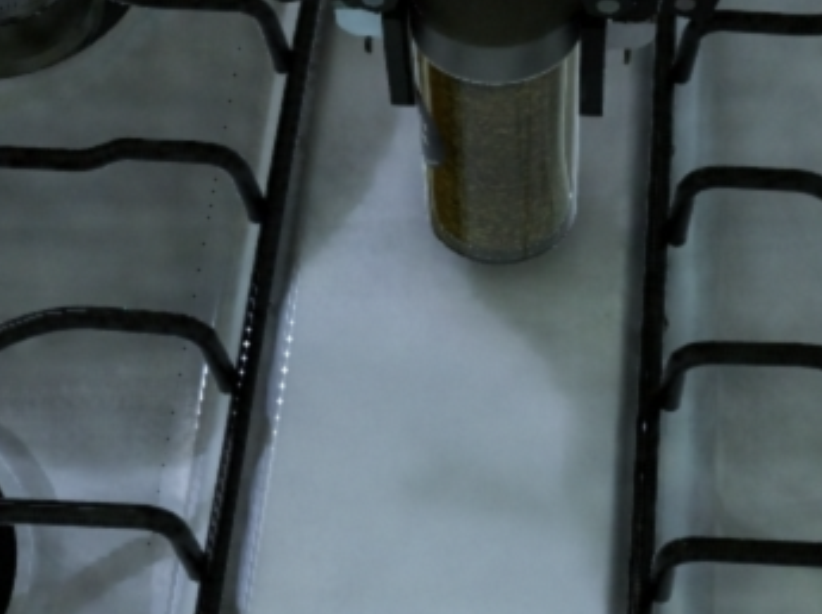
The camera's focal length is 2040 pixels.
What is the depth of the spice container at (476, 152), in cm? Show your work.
Real size ≈ 4.2 cm
Endpoints: (421, 152), (578, 152)
Apparent size = 578 − 421 = 157 px
Depth = focal length × real size / apparent size = 2040 × 4.2 / 157 = 54.6 cm
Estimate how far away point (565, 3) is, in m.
0.50
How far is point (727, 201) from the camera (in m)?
0.62
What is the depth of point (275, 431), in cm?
55.5
